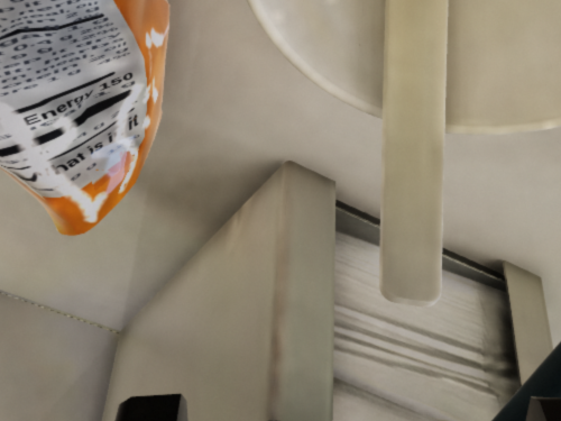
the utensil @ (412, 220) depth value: 14 centimetres.
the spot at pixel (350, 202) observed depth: 35 centimetres.
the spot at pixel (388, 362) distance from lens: 32 centimetres.
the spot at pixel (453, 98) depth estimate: 16 centimetres.
